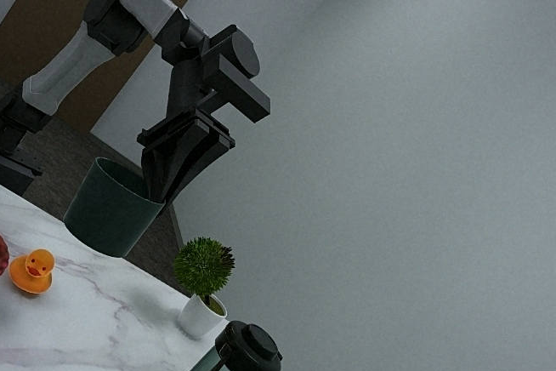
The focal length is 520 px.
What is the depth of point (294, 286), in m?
2.443
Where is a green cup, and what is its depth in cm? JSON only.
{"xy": [110, 190], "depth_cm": 56.1}
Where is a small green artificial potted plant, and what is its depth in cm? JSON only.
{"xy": [204, 267], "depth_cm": 86.9}
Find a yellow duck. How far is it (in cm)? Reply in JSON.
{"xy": [32, 275], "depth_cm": 72.4}
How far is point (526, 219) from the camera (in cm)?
168.6
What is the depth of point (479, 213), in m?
1.846
